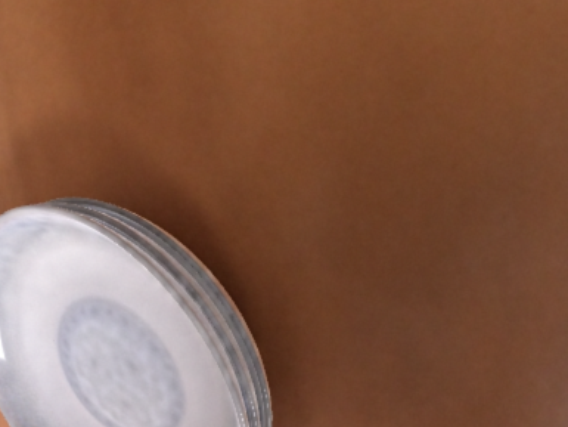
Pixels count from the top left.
### Looking at this photo, what's the depth of the white plate @ (56, 333)?
By my estimate, the white plate @ (56, 333) is 22.8 cm from the camera.

### How long would a straight line from the white plate @ (56, 333) to pixel (55, 374) be?
distance from the white plate @ (56, 333) to pixel (55, 374) is roughly 3.5 cm

### Give the depth of pixel (102, 313) relative to the camera.
Pixel (102, 313) appears at a camera distance of 20.9 cm.

### Which is closer to where the photo was taken from, pixel (260, 86) or pixel (539, 14)?
Of pixel (260, 86) and pixel (539, 14), the shallower in depth is pixel (539, 14).

### At what distance from the camera does pixel (55, 374) appear?
The distance from the camera to pixel (55, 374) is 23.8 cm.

### Tell me the distance from the viewpoint to pixel (407, 253).
By my estimate, pixel (407, 253) is 18.0 cm from the camera.

### Give me the range from the camera to pixel (282, 173).
Pixel (282, 173) appears at a camera distance of 19.3 cm.

